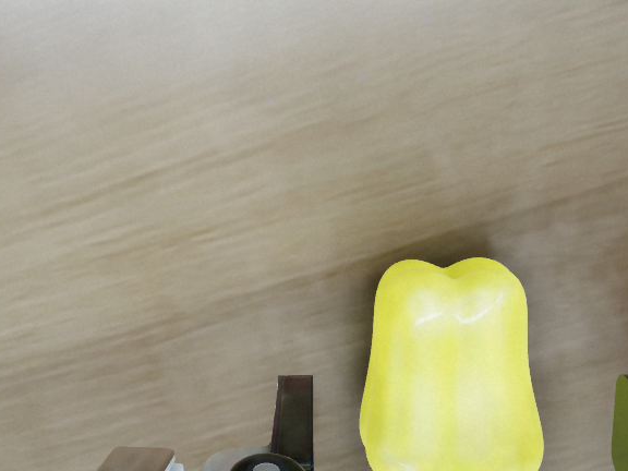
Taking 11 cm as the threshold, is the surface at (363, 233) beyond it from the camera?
yep

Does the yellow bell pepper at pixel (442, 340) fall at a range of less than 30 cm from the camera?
yep

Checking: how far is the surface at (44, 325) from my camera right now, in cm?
around 22.0 cm

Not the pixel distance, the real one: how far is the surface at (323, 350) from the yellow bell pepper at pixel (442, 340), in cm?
around 5.0 cm

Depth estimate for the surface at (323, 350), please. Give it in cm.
around 22.1 cm

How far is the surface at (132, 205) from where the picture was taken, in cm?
around 21.3 cm

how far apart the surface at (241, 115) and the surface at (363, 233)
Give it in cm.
around 4.8 cm

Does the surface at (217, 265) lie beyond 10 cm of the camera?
yep

